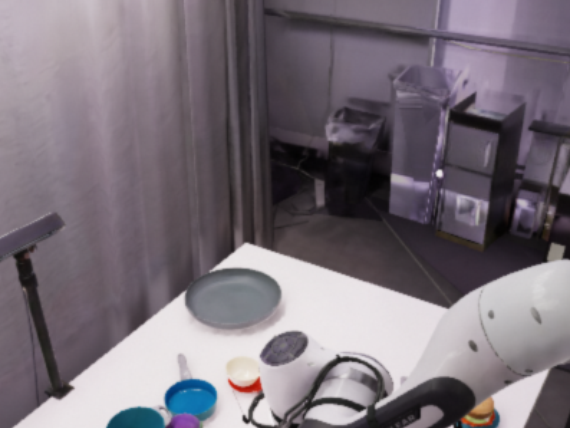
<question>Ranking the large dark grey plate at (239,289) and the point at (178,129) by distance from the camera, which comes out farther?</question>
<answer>The point at (178,129)</answer>
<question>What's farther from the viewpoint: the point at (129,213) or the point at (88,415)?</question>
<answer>The point at (129,213)</answer>
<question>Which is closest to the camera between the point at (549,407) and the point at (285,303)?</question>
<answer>The point at (285,303)</answer>
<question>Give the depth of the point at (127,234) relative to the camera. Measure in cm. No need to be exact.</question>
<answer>Approx. 245 centimetres</answer>
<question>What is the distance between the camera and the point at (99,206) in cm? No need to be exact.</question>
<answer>Approx. 232 centimetres</answer>
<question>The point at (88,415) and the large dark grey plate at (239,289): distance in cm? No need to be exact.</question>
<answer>Approx. 55 centimetres</answer>
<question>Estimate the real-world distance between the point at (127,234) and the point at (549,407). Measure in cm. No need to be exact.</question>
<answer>Approx. 163 centimetres</answer>
